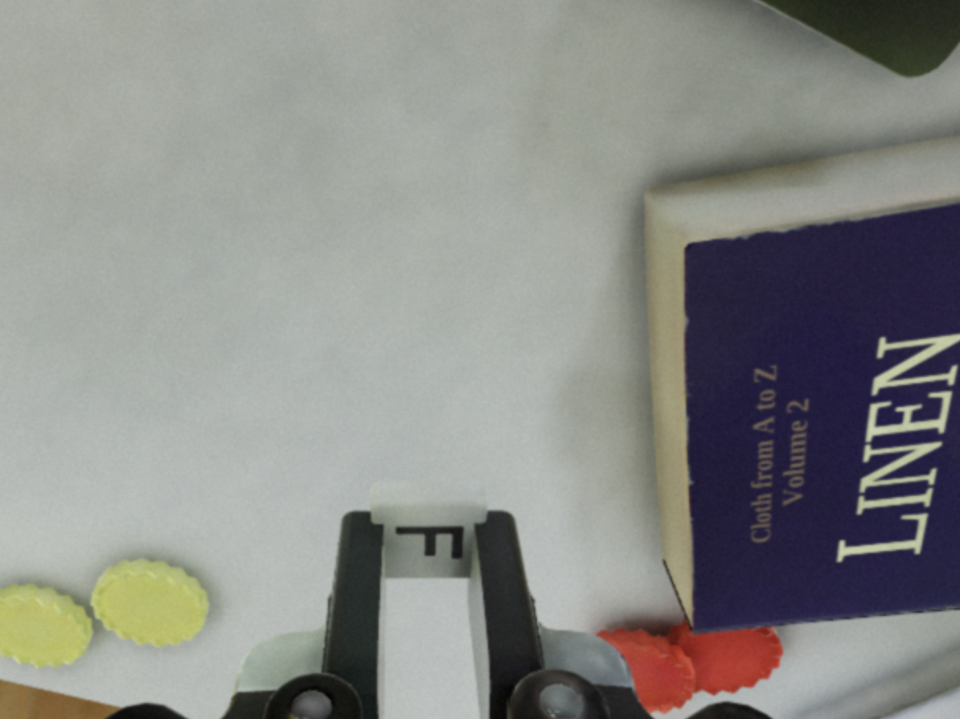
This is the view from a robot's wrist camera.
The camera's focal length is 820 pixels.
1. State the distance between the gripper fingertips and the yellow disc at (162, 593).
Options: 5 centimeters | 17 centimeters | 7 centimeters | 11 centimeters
11 centimeters
